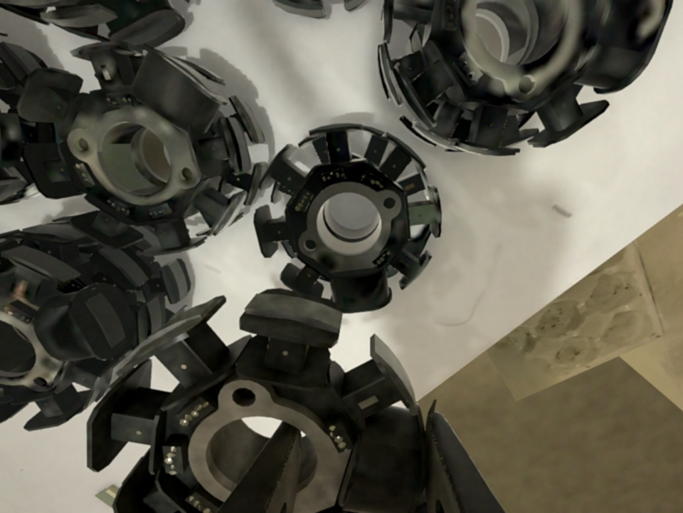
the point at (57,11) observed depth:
132mm
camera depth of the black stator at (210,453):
92mm
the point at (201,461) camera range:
90mm
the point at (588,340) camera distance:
694mm
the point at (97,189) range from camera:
154mm
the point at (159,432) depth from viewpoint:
87mm
